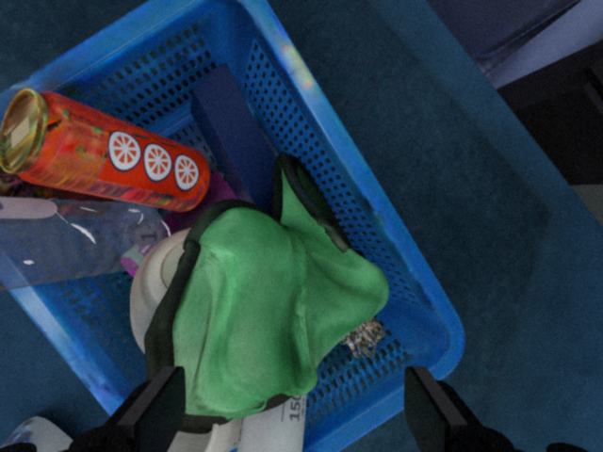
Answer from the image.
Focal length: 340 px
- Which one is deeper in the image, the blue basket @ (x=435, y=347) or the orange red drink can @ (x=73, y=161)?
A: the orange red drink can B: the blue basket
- B
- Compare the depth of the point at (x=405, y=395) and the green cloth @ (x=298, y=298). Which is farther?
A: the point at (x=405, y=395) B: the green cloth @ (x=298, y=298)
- B
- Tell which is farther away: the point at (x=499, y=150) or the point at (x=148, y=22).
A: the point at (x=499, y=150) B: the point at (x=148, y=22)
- A
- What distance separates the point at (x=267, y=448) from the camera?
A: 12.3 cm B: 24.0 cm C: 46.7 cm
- B
